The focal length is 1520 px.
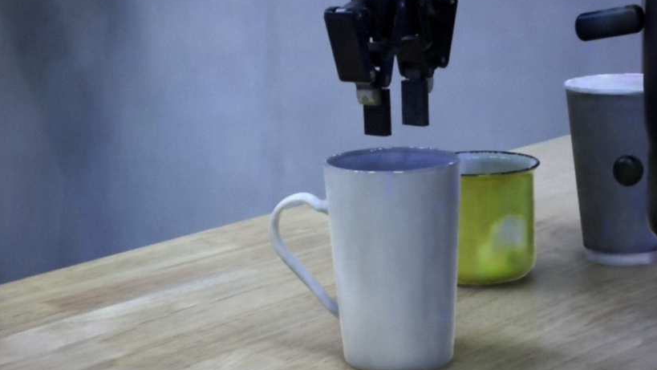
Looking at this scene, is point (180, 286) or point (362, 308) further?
point (180, 286)

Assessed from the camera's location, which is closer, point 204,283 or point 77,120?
point 204,283

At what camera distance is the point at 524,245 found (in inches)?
44.15

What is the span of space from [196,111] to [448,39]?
4.159 feet

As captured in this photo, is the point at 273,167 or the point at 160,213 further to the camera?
the point at 160,213

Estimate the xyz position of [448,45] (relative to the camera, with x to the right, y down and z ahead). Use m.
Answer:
(0.095, -0.110, 1.204)

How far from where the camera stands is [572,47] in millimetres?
2897

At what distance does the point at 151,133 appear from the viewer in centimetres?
252.2

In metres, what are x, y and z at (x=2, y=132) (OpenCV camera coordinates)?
(-0.605, -0.098, 2.819)

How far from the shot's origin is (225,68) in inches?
93.25

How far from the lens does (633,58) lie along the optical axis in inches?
120.29

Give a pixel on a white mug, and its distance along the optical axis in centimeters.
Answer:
(419, 202), 90.4 centimeters

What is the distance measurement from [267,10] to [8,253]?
86.1 centimetres

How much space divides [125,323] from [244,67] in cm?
130.5

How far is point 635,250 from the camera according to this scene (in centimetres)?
115.7

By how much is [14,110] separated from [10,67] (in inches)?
3.14

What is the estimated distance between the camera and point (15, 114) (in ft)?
9.124

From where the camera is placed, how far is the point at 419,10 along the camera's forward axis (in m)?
1.161
